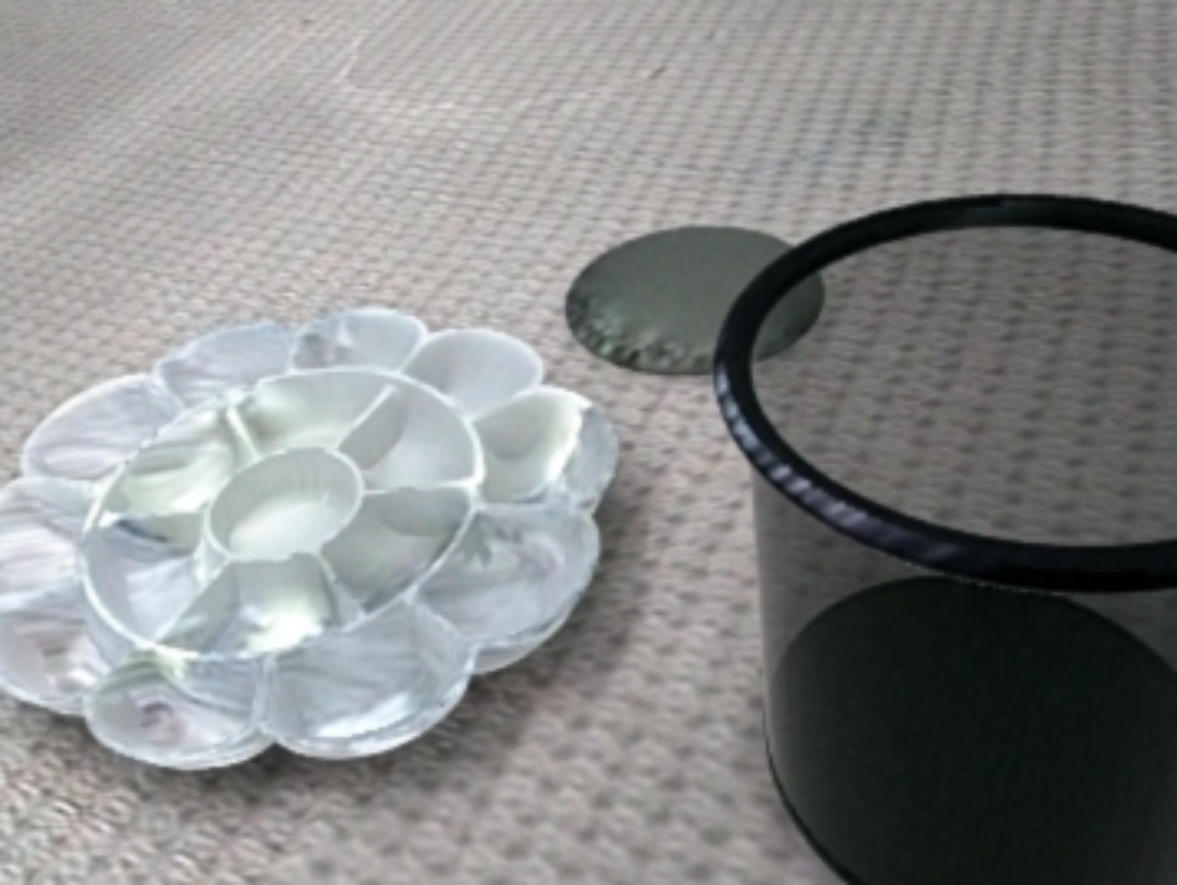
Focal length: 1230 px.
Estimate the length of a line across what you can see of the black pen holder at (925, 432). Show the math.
Actual size ~ 12.6 cm
Edges: (845, 882), (1140, 205)
Size in the image = sqrt((1140 - 845)**2 + (882 - 205)**2) = 738 px
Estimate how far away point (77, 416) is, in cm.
36.2
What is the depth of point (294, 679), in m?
0.271
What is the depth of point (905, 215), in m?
0.217
